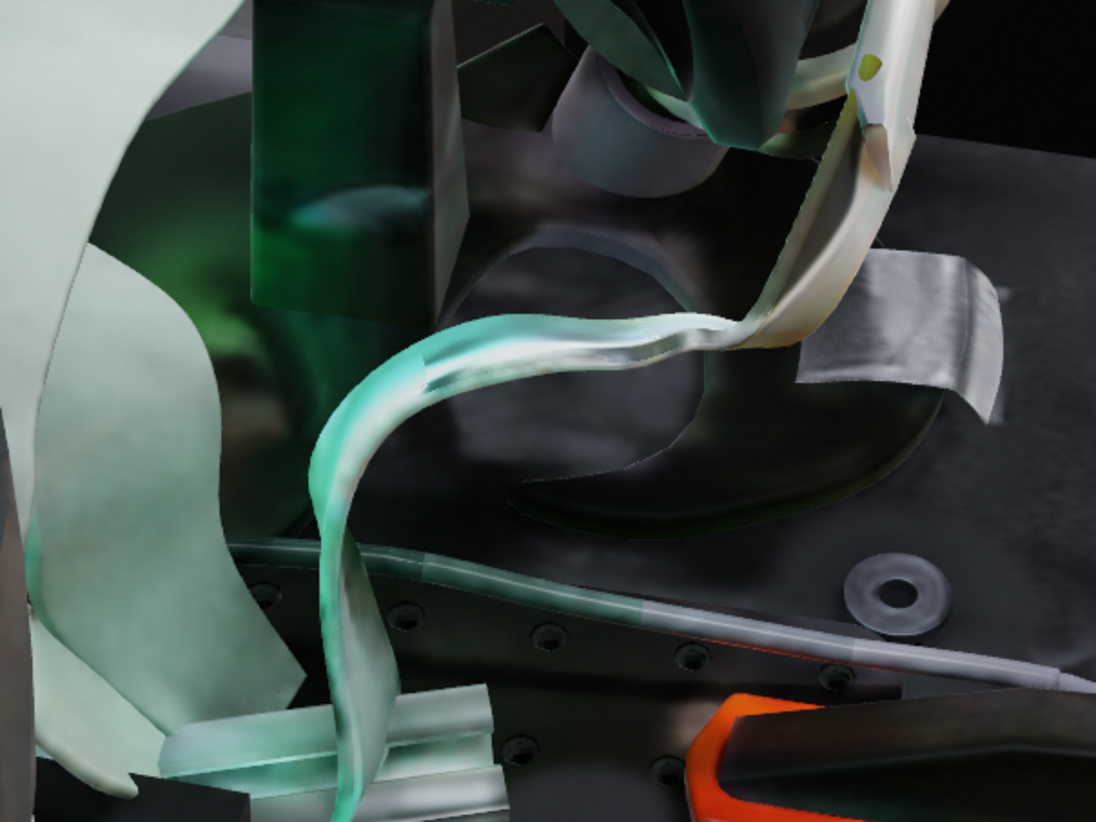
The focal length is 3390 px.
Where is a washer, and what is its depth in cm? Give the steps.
Location: (933, 592)
Edges: (841, 598), (952, 598)
Apparent size = 952 - 841 = 111 px
Real size ≈ 2.0 cm
Depth = focal length · real size / apparent size = 3390 · 2.0 / 111 = 61.1 cm
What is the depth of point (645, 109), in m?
0.669
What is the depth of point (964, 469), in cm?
65.3
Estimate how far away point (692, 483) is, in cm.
63.3
